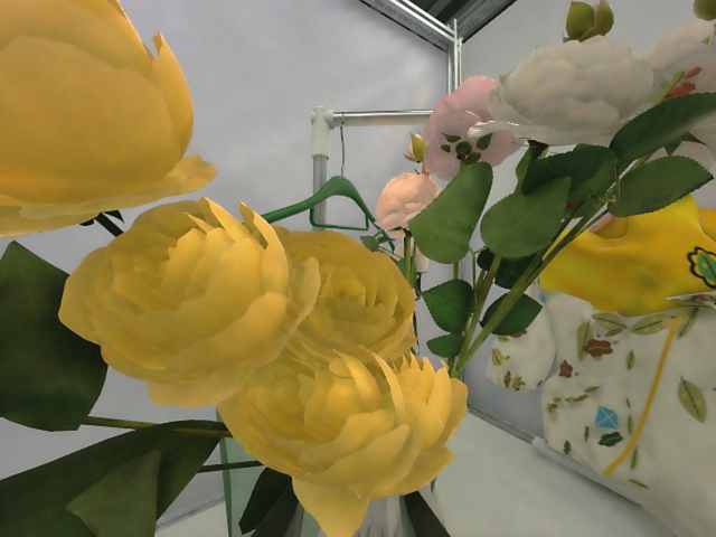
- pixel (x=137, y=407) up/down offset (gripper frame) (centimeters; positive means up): -14.0
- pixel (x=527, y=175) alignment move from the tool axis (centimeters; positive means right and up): (7.7, 12.3)
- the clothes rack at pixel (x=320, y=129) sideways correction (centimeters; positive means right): -4.5
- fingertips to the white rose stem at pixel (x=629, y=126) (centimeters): 17.5
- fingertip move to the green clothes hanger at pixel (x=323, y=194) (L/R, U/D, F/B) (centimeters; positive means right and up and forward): (-3.5, 14.9, 20.7)
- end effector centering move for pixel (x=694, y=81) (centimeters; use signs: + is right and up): (15.6, 16.7)
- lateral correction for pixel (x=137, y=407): left
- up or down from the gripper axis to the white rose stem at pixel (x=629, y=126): up
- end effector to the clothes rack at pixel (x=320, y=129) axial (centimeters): 25.4
